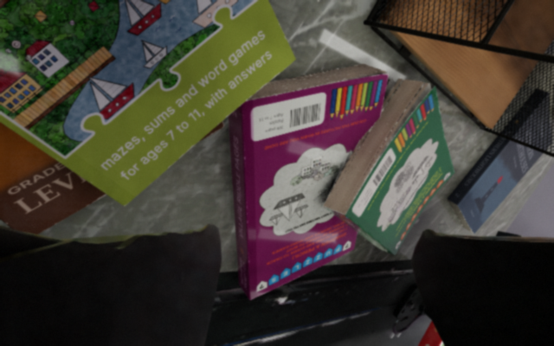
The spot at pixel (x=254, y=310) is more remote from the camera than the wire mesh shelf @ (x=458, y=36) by 2.1 inches.
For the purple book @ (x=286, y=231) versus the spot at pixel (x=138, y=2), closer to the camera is the spot at pixel (x=138, y=2).
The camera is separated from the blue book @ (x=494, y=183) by 22.1 inches.
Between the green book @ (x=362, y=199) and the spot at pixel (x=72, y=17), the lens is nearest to the spot at pixel (x=72, y=17).
